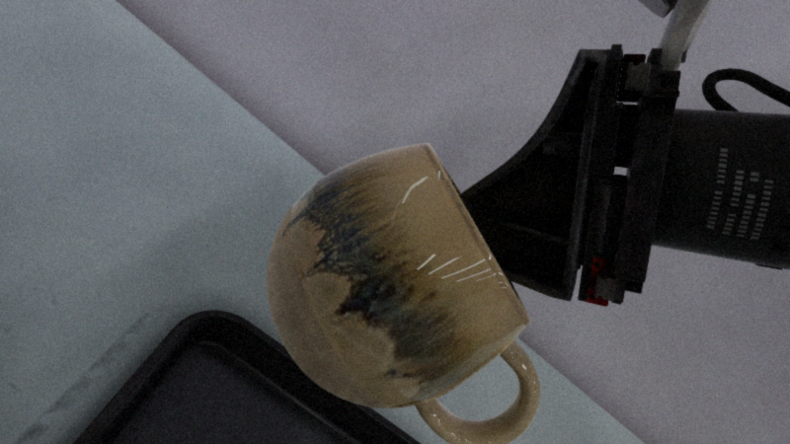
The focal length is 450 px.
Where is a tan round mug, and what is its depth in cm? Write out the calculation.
Position in the image: (402, 236)
Opposite edges: (304, 373), (497, 263)
Size in pixels = √((497 - 304)² + (373 - 263)²) = 222 px
Physical size ≈ 8.1 cm
Depth = focal length × physical size / size in pixels = 450 × 8.1 / 222 = 16.4 cm
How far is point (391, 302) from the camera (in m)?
0.15
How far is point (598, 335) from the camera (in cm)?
59.2
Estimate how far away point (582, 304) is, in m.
0.58
